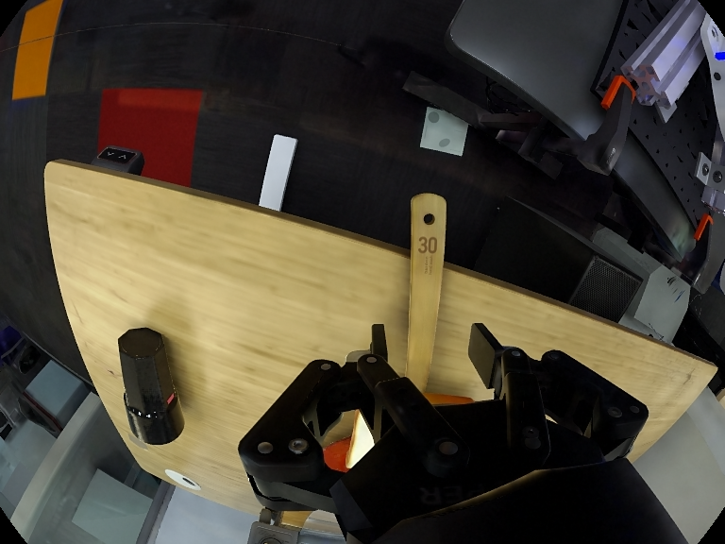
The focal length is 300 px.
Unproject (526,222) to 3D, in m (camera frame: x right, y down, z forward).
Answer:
(0.476, -0.144, 0.767)

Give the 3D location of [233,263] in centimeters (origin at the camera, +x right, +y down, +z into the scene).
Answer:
(-10.2, -0.7, 22.0)

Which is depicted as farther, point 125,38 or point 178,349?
point 125,38

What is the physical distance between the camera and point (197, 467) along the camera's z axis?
41.6cm

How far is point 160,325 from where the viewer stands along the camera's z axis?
25.7 centimetres

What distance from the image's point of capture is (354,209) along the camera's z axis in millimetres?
999

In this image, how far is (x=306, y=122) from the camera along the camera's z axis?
0.868m

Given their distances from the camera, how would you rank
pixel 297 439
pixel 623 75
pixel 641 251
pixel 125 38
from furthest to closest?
pixel 125 38
pixel 641 251
pixel 623 75
pixel 297 439

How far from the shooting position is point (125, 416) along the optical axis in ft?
1.213

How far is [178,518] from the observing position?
1.811 feet

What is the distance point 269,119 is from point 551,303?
37.69 inches

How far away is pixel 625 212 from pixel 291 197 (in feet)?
4.501

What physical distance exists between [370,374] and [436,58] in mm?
983

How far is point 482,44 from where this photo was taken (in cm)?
18.2

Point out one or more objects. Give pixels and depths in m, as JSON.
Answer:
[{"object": "wooden spatula", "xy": [426, 262], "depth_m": 0.202}]

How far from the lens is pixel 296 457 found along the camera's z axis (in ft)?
0.220

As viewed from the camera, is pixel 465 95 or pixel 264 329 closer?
pixel 264 329

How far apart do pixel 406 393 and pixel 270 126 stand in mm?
996
